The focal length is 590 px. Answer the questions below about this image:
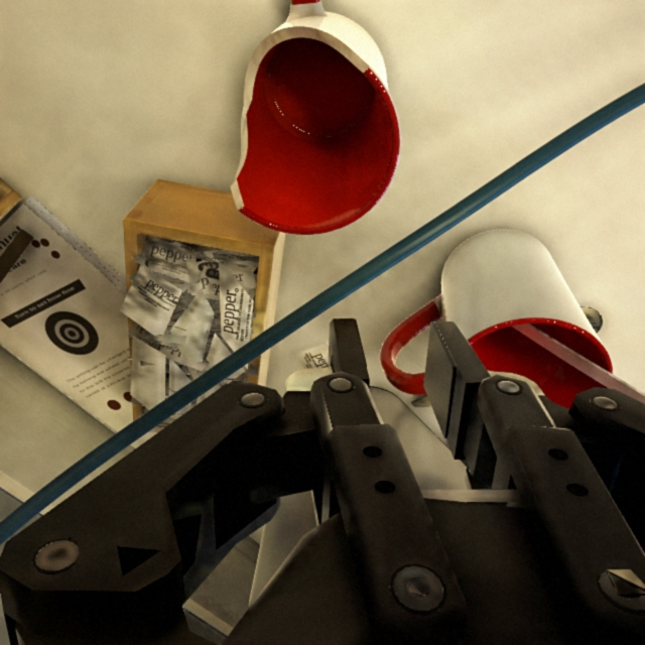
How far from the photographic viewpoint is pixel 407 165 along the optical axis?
1.224ft

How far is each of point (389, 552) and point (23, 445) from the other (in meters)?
0.471

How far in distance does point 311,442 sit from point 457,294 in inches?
10.00

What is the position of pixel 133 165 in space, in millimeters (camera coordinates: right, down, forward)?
(-125, -103, 391)

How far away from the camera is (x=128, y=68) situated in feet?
1.165

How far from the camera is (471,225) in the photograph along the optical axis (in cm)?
39.2

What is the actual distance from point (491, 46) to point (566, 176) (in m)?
0.093

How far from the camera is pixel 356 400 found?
11.8cm

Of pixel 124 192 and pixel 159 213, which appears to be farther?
pixel 124 192

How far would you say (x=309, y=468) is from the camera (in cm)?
12.1

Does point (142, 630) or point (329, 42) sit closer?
point (142, 630)

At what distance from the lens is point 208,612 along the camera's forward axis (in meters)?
0.538

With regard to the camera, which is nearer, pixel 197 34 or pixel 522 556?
pixel 522 556

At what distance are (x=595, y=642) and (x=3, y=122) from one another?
1.400 ft

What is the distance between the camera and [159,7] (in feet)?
1.096

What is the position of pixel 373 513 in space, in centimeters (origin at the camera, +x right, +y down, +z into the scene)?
(0.7, 2.6, 8.1)

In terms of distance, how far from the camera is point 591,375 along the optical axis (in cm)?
31.8
